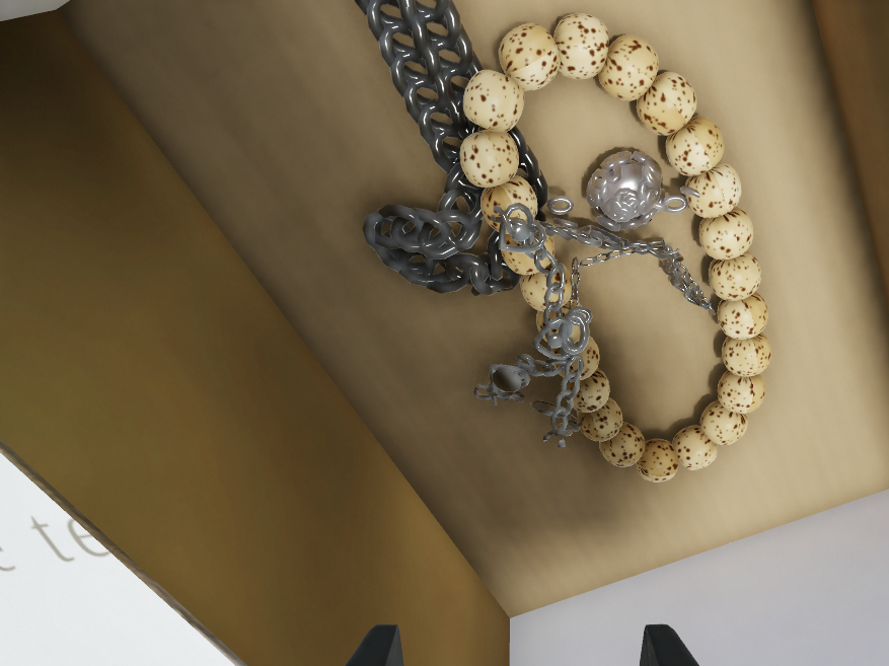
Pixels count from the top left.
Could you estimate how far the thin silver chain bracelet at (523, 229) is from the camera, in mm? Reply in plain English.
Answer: About 127 mm from the camera.
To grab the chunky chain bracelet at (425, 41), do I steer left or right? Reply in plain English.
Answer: Should be left.
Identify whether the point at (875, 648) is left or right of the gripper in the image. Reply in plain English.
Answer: I'd say right.
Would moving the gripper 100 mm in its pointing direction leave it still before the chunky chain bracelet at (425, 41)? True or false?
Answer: False
